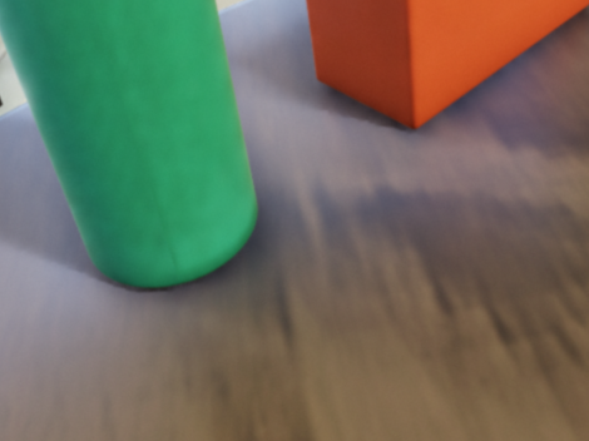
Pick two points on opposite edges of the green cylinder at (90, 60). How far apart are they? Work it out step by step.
Actual size ≈ 2.7 cm
Edge pixels: (21, 88), (217, 9)
Size in the image = √((217 - 21)² + (88 - 9)²) = 211 px
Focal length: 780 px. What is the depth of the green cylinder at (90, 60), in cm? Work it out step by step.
Depth = focal length · actual size / size in the image = 780 · 2.7 / 211 = 10.0 cm
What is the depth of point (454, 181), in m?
0.134
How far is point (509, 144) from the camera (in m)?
0.141
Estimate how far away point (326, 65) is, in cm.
15.6
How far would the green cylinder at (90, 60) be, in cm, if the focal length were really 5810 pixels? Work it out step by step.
Depth = focal length · actual size / size in the image = 5810 · 2.7 / 211 = 74.3 cm
